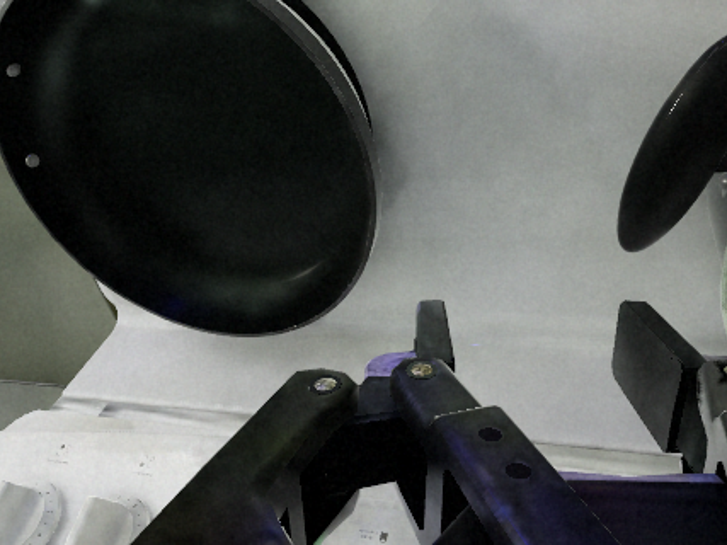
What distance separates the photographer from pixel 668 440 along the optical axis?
13.0 cm

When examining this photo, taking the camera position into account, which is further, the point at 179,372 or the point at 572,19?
the point at 179,372

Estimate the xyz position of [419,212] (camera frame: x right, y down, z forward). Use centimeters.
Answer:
(4.0, -4.3, 43.4)

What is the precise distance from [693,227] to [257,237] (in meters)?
0.298

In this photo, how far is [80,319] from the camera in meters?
0.617

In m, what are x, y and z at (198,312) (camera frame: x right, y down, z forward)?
(-0.130, 0.032, 0.488)

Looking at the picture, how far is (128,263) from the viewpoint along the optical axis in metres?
0.492

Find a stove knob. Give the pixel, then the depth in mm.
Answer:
[29, 511], 406 mm

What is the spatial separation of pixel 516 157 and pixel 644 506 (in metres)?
0.326

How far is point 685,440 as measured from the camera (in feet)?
0.414

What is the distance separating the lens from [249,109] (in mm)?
402

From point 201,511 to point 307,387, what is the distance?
35 mm

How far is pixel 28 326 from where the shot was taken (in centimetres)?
65.0

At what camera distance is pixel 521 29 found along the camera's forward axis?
343 millimetres

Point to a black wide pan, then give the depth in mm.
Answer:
[166,162], 448 mm

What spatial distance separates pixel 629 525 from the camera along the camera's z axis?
0.083 metres

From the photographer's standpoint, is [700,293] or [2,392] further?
[2,392]

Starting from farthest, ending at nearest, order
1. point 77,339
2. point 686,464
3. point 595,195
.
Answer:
point 77,339, point 595,195, point 686,464

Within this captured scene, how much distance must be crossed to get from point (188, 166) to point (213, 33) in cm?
10.2
